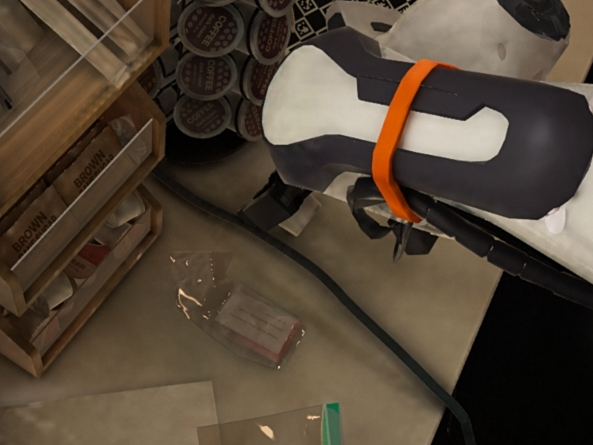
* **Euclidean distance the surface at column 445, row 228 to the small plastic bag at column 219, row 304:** 0.381 metres
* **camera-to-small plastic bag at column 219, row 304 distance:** 0.798 metres
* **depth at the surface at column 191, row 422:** 0.758 metres
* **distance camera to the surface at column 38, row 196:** 0.645 metres
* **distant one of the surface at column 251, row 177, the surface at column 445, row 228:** the surface at column 251, row 177
